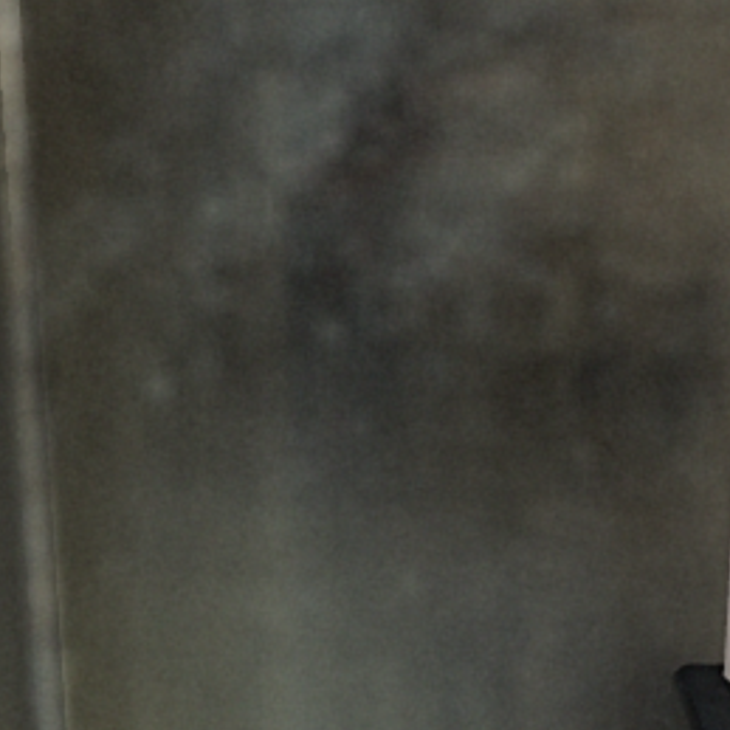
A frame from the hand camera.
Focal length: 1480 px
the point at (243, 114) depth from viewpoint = 0.203 m
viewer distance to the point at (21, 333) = 0.209 m
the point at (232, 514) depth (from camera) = 0.215 m
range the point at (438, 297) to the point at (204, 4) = 0.049 m
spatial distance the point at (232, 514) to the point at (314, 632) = 0.022 m
